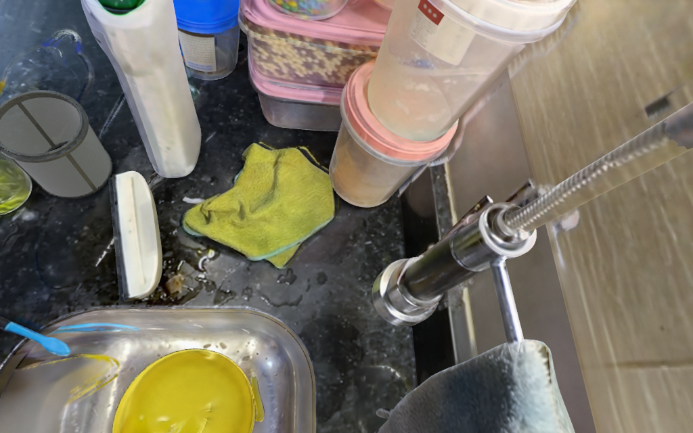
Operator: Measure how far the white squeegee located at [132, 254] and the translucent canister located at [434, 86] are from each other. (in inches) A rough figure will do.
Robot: ~14 inches
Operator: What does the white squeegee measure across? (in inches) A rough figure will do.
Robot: ~2 inches
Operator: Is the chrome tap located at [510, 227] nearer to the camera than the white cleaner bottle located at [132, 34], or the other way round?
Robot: The chrome tap
